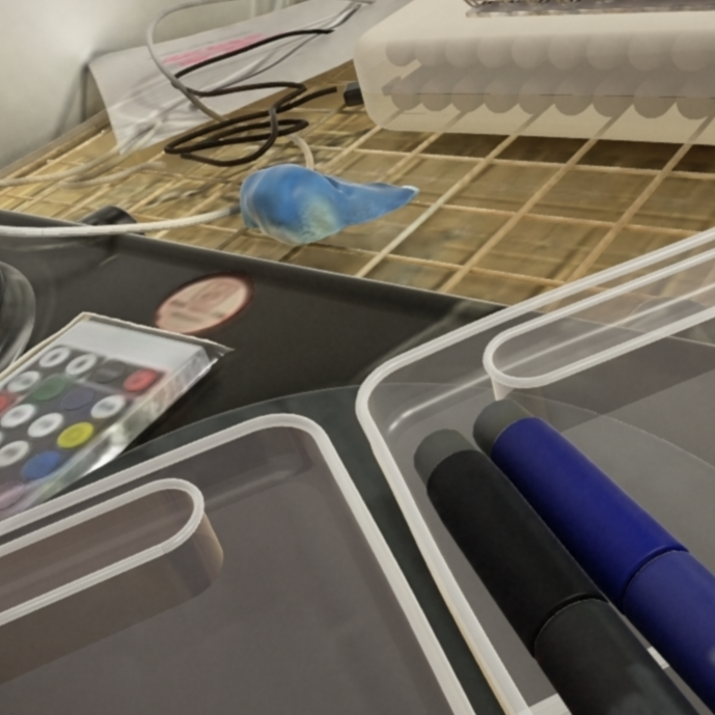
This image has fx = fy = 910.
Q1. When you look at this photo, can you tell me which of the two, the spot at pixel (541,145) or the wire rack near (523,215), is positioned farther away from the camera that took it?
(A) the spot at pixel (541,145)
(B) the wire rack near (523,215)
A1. A

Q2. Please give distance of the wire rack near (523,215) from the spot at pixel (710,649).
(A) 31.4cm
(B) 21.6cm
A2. B

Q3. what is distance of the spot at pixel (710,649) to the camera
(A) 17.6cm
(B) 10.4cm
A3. B

